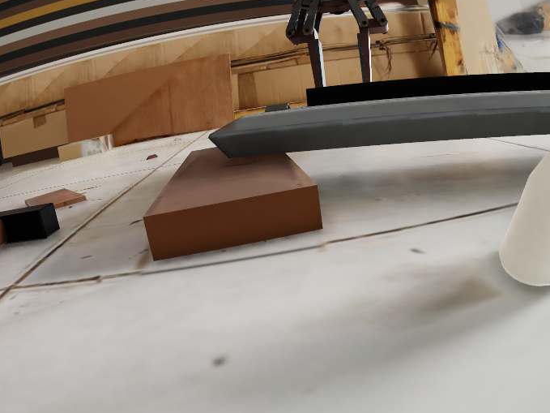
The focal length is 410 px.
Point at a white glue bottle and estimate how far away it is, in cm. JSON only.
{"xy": [546, 220], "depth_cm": 8.5}
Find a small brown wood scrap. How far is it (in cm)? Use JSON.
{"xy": [61, 199], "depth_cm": 29.7}
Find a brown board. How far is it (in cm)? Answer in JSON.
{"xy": [236, 196], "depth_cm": 15.5}
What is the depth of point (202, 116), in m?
0.96
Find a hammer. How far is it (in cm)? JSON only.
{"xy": [13, 227], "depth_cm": 19.5}
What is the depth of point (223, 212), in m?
0.15
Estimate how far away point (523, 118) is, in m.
0.19
